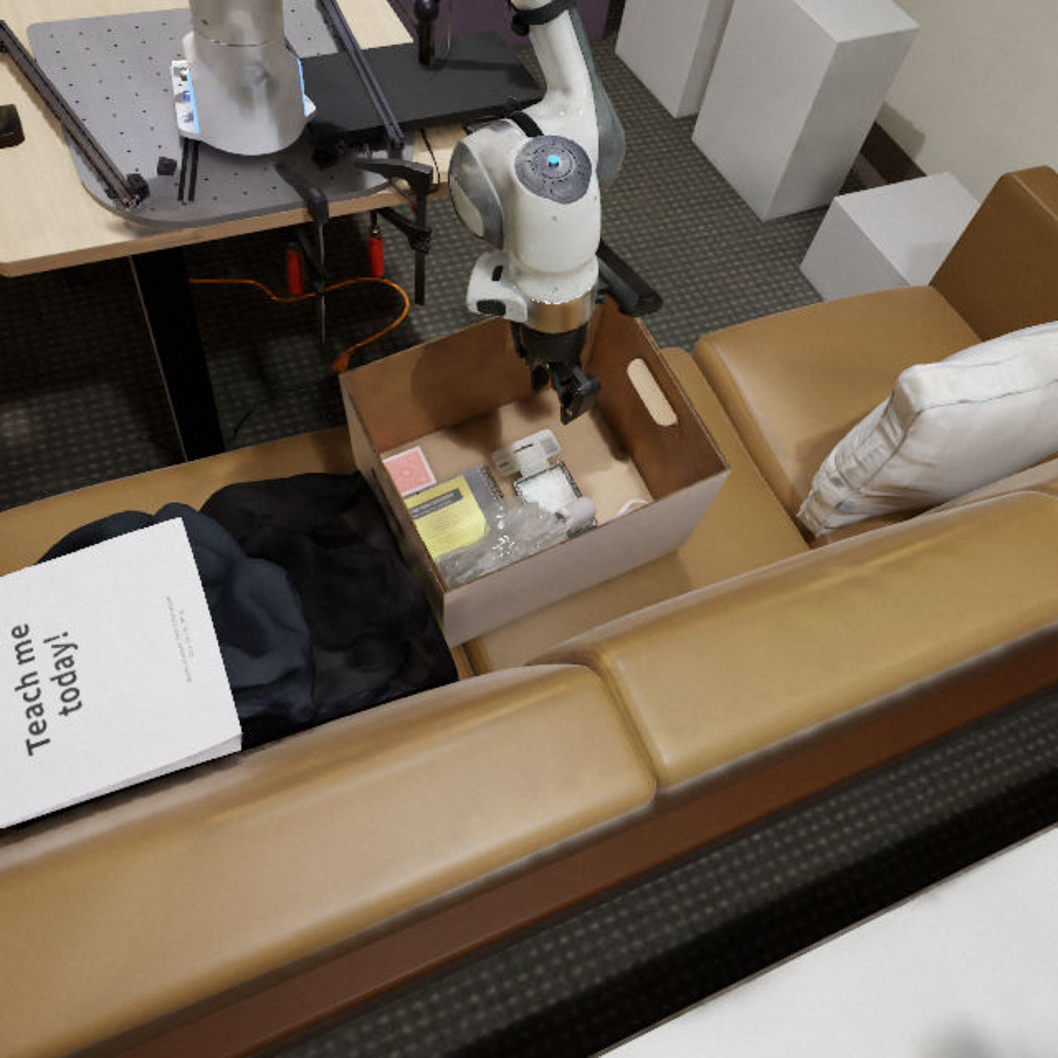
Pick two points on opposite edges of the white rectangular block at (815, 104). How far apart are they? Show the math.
Real size ~ 45.3 cm
Edges: (717, 57), (869, 131)
Size in pixels = sqrt((869 - 717)**2 + (131 - 57)**2) = 169 px
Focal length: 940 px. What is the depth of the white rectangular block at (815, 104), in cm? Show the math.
Distance from the camera = focal length * real size / size in pixels = 940 * 45.3 / 169 = 252.0 cm
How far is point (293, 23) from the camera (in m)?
1.47
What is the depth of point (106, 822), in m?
0.77
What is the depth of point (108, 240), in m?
1.18
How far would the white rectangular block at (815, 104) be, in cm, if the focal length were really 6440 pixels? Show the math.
Distance from the camera = focal length * real size / size in pixels = 6440 * 45.3 / 169 = 1726.2 cm
